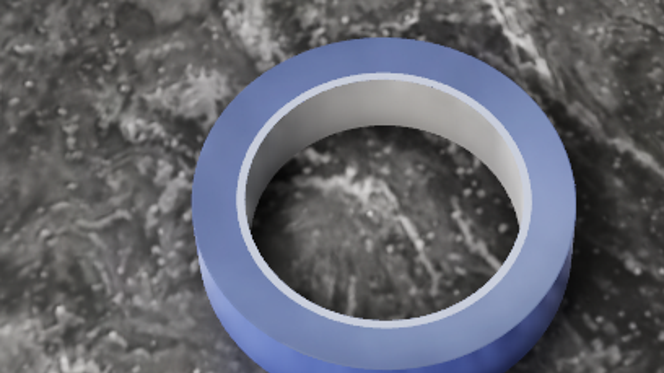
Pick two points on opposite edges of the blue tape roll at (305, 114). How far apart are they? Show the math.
Actual size ≈ 10.4 cm
Opposite edges: (194, 223), (574, 223)
Size in pixels = 574 - 194 = 380 px
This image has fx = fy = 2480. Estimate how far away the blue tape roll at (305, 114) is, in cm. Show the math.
Distance = focal length * actual size / size in pixels = 2480 * 10.4 / 380 = 67.9 cm
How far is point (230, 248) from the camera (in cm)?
67.0
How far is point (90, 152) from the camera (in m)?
0.711
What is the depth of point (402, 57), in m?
0.701
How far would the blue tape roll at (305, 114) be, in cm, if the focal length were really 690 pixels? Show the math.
Distance = focal length * actual size / size in pixels = 690 * 10.4 / 380 = 18.9 cm
